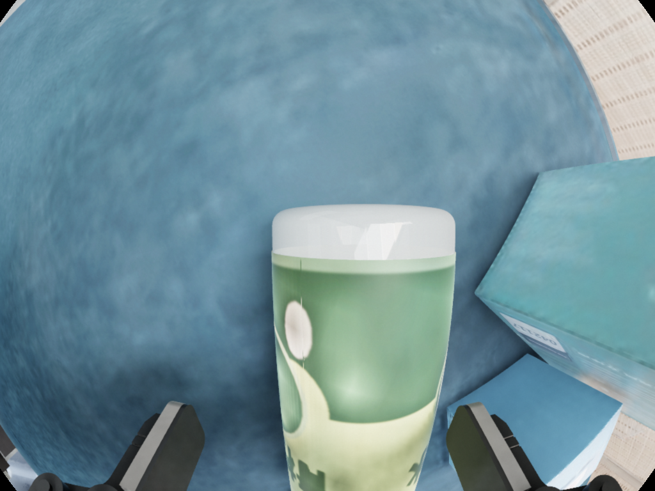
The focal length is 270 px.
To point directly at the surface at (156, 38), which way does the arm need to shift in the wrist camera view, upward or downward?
up
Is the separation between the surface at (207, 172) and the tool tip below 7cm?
no
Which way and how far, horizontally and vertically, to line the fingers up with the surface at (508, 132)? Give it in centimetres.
11.0 to the right and 11.0 up
